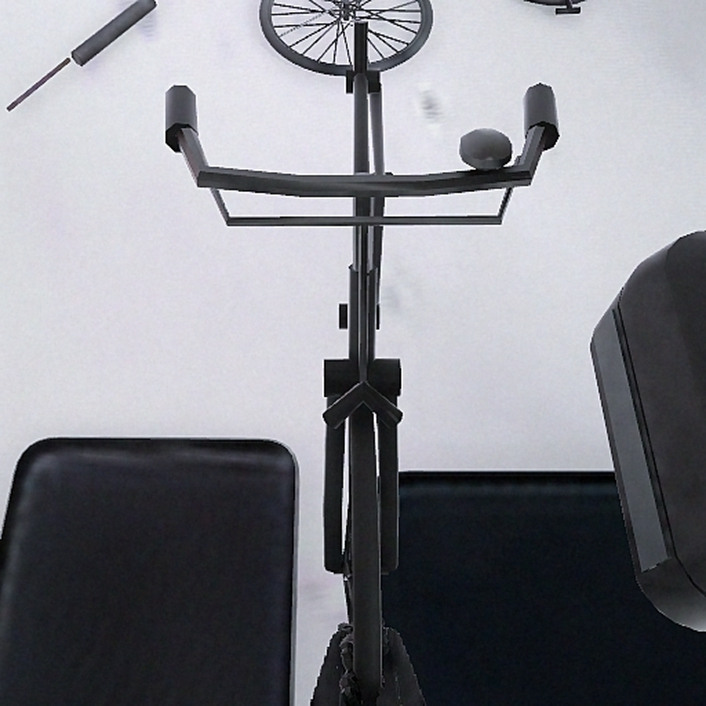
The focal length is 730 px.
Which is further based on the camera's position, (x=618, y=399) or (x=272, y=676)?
(x=272, y=676)

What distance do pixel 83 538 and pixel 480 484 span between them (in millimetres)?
101

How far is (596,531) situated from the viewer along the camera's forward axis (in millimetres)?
174

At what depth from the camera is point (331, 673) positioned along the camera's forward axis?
0.103 m

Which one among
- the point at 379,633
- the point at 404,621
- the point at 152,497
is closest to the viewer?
the point at 379,633

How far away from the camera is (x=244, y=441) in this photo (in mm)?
199

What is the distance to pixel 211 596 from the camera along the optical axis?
0.180m

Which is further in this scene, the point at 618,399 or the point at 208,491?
the point at 208,491

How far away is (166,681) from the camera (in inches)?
6.72

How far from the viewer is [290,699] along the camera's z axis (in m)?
0.170

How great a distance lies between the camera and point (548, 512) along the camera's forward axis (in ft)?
0.578

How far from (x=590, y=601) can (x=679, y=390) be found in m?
0.107

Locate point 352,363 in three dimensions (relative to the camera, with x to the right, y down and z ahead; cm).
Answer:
(0.0, 0.2, 11.4)

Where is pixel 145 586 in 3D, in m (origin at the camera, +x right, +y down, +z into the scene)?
(-0.051, 0.058, 0.181)

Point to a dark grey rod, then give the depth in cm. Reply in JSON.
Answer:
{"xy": [119, 22], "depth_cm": 27.8}

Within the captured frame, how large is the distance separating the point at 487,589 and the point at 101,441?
107 mm

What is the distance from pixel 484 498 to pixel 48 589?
0.109 meters

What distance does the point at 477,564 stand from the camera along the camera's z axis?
169 mm
